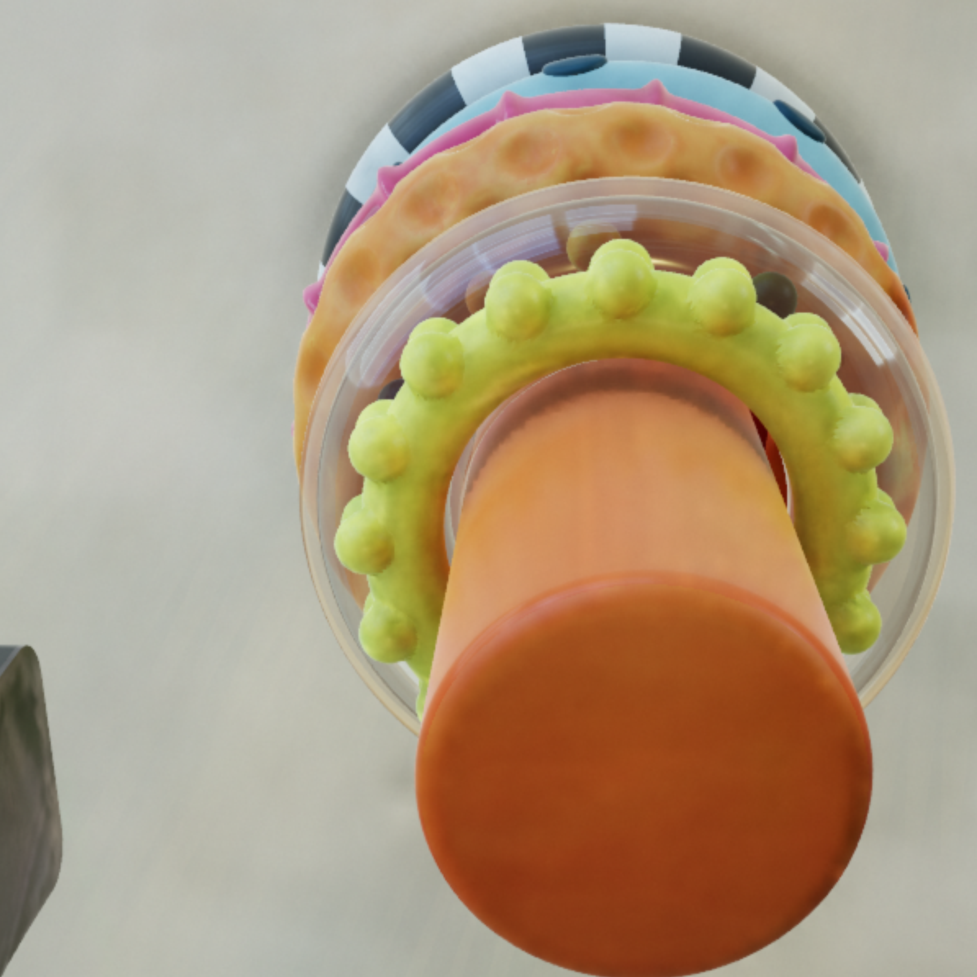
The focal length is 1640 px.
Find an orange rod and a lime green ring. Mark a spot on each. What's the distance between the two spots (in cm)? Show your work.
Orange rod: at (640, 697), depth ≈ 13.4 cm
Lime green ring: at (475, 367), depth ≈ 18.3 cm
Gap across the image ≈ 3.8 cm
Depth gap = 18.3 − 13.4 = 4.9 cm
Total distance = √(gap across the image² + depth gap²) = √(3.8² + 4.9²) = 6.2 cm
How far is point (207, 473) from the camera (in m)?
0.33
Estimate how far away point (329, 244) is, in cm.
29.1
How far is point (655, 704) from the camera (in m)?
0.13
